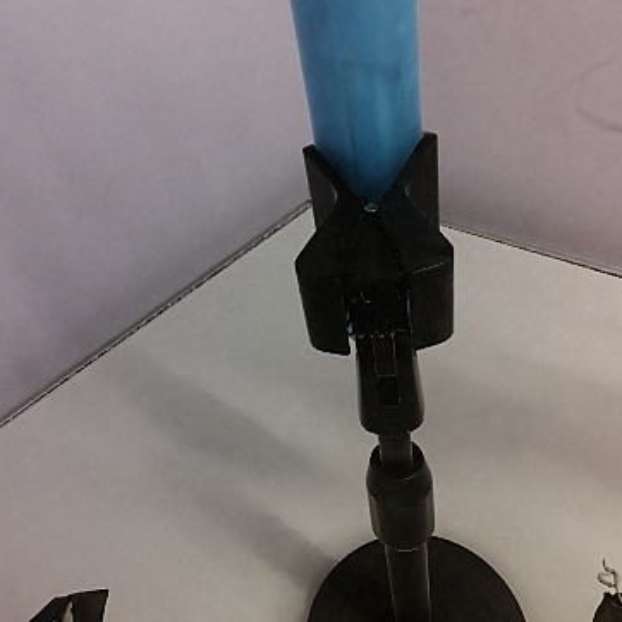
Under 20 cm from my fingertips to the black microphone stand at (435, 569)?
No.
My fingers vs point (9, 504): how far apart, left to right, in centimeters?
Looks like 21.6 cm left.
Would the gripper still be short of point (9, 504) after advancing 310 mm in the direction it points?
No.
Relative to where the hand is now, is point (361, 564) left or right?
Point (361, 564)? right.
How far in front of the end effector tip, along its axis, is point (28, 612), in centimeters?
Roughly 17.1 cm.
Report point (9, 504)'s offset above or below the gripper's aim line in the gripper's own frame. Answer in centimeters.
For the arm to point straight at point (9, 504), its up/down shift in gripper coordinates is 23.0 cm down.
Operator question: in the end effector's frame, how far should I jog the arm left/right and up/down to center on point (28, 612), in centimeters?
Aligning the claw with point (28, 612) in the gripper frame takes 17.2 cm left and 23.8 cm down.
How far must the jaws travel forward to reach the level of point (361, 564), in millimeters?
173 mm ahead.
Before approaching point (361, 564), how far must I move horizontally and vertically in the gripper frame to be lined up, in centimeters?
The alignment correction needed for point (361, 564) in gripper coordinates is 1.6 cm right and 19.3 cm down.
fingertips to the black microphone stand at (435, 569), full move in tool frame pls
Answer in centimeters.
The gripper should go 5.3 cm right, 18.8 cm down and 16.6 cm forward.
